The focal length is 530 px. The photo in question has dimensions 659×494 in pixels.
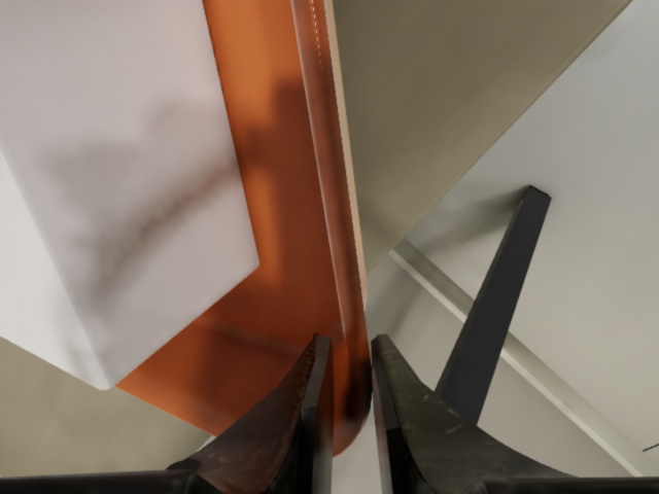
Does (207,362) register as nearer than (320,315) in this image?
No

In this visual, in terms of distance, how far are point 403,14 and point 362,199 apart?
2.43 inches

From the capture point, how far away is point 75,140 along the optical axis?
11.1 centimetres

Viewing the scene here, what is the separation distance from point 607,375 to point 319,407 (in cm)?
112.8

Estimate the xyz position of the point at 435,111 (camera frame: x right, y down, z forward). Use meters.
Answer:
(0.032, -0.041, 0.161)

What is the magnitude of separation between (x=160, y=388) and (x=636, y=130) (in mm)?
874

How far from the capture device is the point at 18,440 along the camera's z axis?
45.9 cm

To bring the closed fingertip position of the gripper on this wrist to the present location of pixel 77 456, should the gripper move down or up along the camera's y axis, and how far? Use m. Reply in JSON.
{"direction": "down", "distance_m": 0.141}

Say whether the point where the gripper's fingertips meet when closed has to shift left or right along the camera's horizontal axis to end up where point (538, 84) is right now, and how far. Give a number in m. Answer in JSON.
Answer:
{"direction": "right", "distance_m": 0.052}

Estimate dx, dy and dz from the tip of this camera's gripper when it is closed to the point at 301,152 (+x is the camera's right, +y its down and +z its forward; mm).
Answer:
(-12, -48, -1)

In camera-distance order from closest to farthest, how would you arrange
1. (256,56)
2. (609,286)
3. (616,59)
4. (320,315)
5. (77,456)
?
(256,56) < (320,315) < (77,456) < (616,59) < (609,286)

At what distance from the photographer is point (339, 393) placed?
14.6cm

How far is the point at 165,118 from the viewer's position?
12.9 cm

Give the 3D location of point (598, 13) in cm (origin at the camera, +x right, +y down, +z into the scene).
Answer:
(6.7, -5.8, 13.1)

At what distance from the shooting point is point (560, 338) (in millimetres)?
1062

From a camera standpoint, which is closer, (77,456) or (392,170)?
(392,170)

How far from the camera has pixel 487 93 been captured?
15.2 cm

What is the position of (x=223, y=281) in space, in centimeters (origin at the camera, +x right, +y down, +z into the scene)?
(-3.2, 1.0, 15.8)

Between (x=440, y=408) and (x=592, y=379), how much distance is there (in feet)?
3.721

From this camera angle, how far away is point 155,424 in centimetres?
33.2

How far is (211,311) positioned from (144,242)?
0.078m

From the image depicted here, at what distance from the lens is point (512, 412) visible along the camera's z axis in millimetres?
982

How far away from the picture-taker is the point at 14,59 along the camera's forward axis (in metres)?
0.098

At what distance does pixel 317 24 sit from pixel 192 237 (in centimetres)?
7.7

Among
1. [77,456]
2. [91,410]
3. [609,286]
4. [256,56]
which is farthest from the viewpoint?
[609,286]

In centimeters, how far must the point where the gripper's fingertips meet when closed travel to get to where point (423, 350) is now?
85.1
